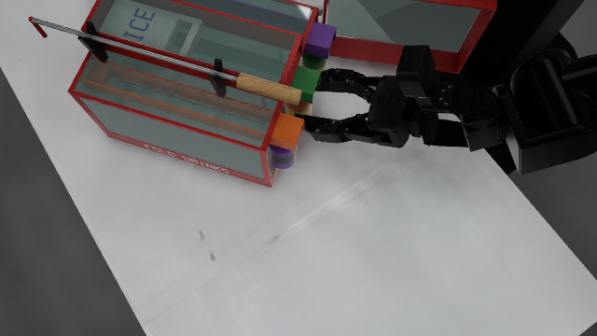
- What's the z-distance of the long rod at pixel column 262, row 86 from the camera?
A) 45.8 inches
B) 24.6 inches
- B
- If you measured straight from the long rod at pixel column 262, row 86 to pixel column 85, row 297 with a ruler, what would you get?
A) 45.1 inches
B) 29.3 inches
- A
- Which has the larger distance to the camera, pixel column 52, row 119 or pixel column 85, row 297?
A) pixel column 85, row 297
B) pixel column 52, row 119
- A
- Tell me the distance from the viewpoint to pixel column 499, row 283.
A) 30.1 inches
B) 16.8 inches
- A
